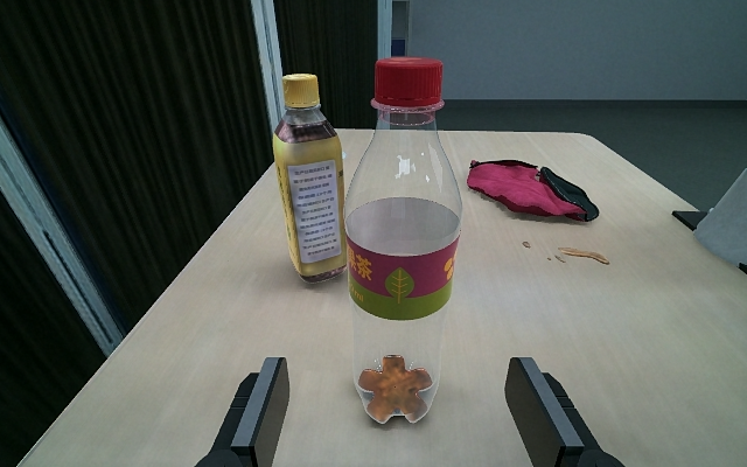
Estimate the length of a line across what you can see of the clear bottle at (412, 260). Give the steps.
Real size ≈ 5.7 cm
Edge pixels: (347, 260), (454, 260)
Size in the image = 454 - 347 = 107 px
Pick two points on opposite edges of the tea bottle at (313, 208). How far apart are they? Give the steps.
Real size ≈ 17.7 cm
Edge pixels: (302, 107), (322, 281)
Size in the image = √((322 - 302)² + (281 - 107)²) = 175 px
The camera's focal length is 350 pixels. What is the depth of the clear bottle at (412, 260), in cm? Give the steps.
Distance = focal length · real size / size in the image = 350 · 5.7 / 107 = 18.6 cm
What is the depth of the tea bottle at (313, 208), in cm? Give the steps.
Distance = focal length · real size / size in the image = 350 · 17.7 / 175 = 35.4 cm
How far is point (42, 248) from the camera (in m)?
0.636
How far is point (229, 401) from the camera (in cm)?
27.0
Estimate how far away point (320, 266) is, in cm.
36.8
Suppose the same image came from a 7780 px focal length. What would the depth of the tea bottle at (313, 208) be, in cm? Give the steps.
Distance = focal length · real size / size in the image = 7780 · 17.7 / 175 = 786.9 cm
